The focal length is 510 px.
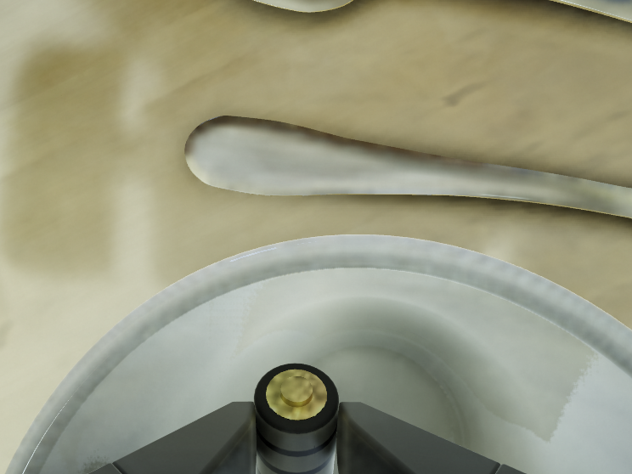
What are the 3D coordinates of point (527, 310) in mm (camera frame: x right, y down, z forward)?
(21, 7, 55)

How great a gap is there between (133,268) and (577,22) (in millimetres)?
159

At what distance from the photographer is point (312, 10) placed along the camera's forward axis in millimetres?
159

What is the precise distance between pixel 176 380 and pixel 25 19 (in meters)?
0.17

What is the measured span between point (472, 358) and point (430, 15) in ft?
0.35

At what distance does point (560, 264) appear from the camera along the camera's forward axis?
0.492ft

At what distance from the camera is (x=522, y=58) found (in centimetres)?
15.9

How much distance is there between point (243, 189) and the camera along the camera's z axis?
16.0cm

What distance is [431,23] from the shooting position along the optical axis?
0.538 ft

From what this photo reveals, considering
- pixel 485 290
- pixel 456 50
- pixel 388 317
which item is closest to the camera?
pixel 485 290

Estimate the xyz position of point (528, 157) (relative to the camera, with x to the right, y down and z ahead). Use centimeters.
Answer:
(6.3, -2.4, 15.5)

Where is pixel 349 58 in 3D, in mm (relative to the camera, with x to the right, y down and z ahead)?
(11, -59, 165)

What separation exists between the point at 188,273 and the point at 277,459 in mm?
86

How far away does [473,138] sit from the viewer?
157mm

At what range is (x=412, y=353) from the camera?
144mm

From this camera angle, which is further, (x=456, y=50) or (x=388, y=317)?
(x=456, y=50)

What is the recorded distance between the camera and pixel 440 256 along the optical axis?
54mm

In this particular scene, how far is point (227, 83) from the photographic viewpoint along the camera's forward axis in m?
0.17

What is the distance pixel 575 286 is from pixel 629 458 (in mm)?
85

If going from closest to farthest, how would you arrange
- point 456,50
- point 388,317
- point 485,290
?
point 485,290
point 388,317
point 456,50

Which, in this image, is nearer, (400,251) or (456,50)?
(400,251)

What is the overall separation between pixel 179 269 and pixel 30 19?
114 millimetres
